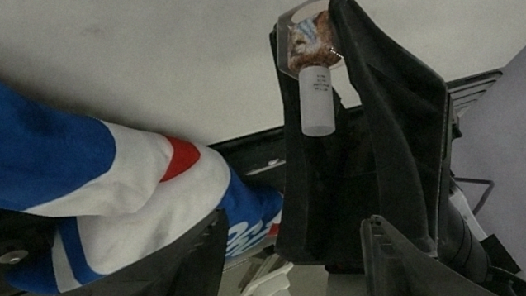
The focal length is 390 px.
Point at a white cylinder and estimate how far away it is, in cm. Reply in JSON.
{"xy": [311, 93], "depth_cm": 18.2}
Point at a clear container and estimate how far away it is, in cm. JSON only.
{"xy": [315, 29], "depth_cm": 18.5}
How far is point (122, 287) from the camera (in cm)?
8.1
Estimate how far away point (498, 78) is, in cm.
78.7
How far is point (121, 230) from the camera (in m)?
0.369
